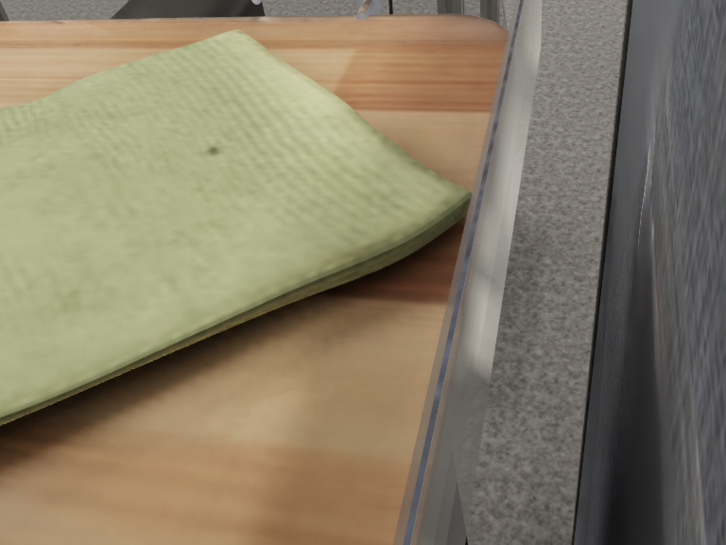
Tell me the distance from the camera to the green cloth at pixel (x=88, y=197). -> 14.8 centimetres
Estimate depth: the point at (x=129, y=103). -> 17.4 centimetres
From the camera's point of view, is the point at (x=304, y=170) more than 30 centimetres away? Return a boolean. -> False
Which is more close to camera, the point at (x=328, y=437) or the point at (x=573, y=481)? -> The point at (x=328, y=437)
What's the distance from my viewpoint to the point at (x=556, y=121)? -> 124.1 centimetres
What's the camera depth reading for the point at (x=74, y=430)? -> 11.8 centimetres
